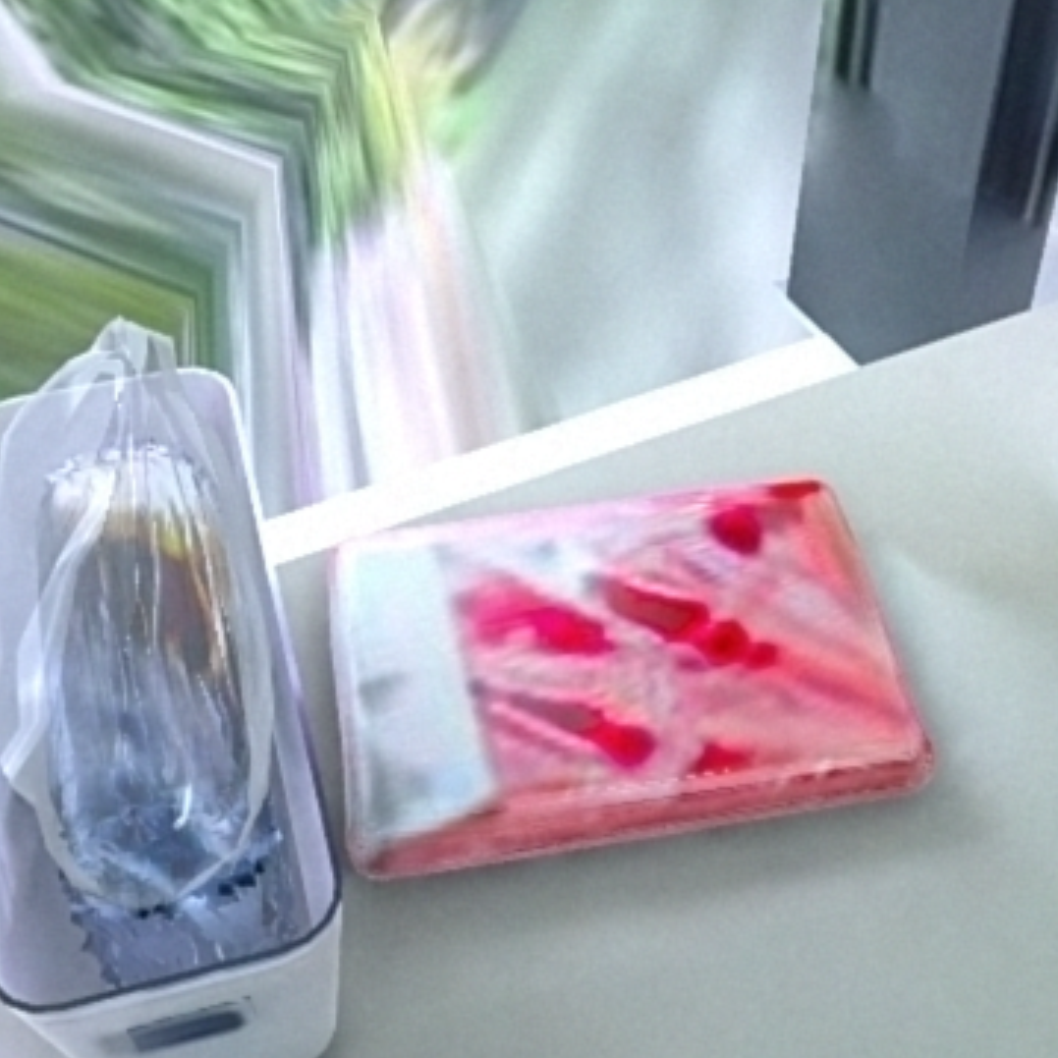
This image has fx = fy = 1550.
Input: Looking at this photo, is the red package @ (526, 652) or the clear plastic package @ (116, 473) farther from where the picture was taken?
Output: The red package.
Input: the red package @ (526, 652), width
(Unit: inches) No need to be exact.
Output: About 8 inches.
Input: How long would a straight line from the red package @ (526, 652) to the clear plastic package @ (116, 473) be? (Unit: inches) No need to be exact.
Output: About 7 inches.
